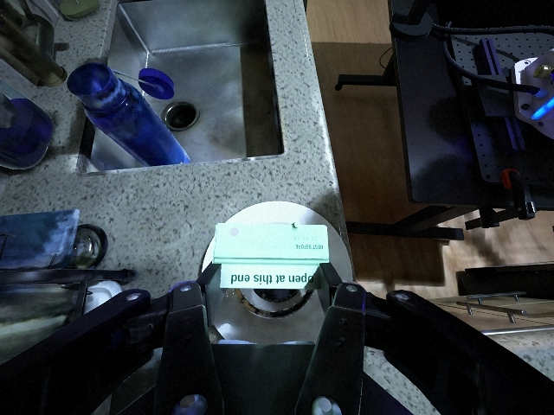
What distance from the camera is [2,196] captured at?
0.400 metres

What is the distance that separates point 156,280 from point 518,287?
1.244 meters

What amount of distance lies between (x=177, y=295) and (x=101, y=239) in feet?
1.242

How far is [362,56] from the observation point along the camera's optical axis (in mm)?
1642

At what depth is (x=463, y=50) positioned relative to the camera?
1.880ft

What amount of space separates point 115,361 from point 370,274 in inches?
49.16

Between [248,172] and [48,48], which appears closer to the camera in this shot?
[248,172]

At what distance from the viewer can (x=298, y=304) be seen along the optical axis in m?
0.250

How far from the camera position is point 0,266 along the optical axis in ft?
0.965

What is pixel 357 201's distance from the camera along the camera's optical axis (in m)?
1.291

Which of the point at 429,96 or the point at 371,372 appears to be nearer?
the point at 371,372

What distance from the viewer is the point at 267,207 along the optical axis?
0.358 meters

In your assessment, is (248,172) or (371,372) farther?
(248,172)

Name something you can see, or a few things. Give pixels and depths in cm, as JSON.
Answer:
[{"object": "green juice box", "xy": [277, 263], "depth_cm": 12.6}, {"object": "blue water bottle", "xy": [122, 117], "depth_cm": 35.3}]

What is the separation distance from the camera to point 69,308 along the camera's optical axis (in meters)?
0.264

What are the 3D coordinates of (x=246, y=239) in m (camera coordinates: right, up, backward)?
(-0.018, -0.019, -0.130)

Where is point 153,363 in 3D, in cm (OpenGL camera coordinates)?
(-17.3, -21.9, -31.0)

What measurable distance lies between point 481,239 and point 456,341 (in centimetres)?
156.3
